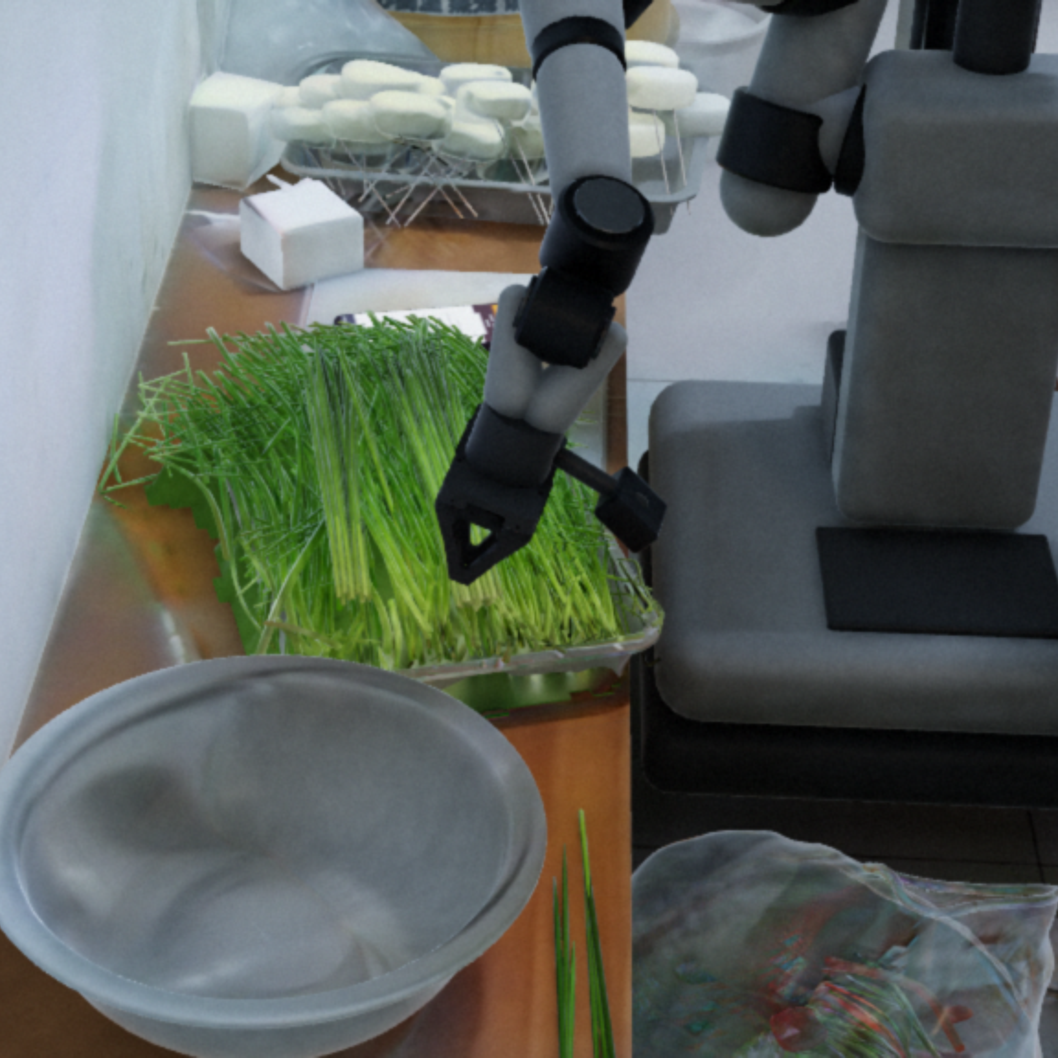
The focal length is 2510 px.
> Tell me if the white box at column 302, row 241 would slide into a 0.05 meters opening without touching the sides.
[A] Yes
[B] No
[B] No
> For this image, determine the depth of the skewered white food at column 660, row 65.
[A] 2.49 meters
[B] 1.40 meters
[A] 2.49 meters
